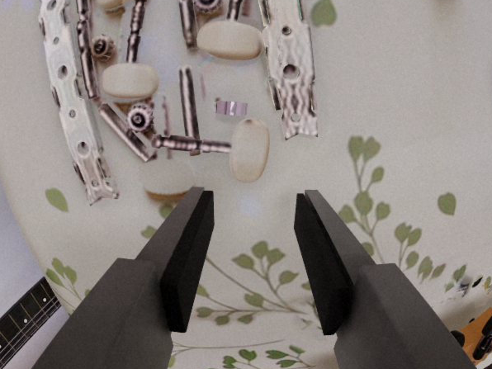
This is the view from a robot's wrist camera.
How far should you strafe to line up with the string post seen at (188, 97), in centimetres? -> 2.3 cm to the left
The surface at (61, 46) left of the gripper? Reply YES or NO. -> YES
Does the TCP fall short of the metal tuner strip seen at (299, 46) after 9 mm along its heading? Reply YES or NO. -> YES
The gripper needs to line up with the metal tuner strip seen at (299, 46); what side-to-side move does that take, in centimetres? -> 1.6 cm to the right
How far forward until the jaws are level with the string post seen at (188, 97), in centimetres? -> Around 1.8 cm
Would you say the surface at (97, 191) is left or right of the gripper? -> Left
